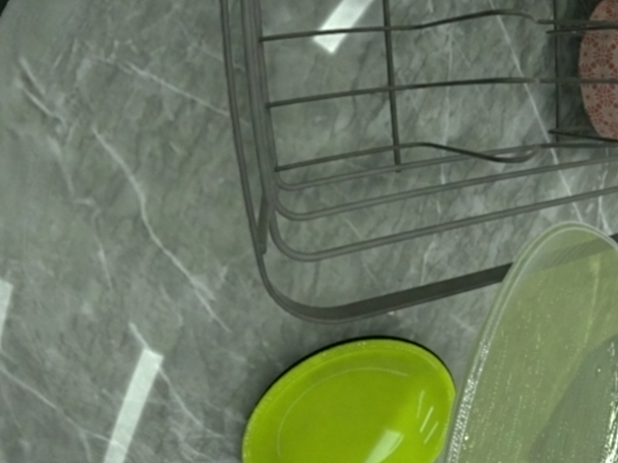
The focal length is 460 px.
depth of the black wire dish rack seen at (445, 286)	15.3 centimetres
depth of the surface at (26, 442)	24.6 centimetres
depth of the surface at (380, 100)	24.5 centimetres
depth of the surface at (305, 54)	22.9 centimetres
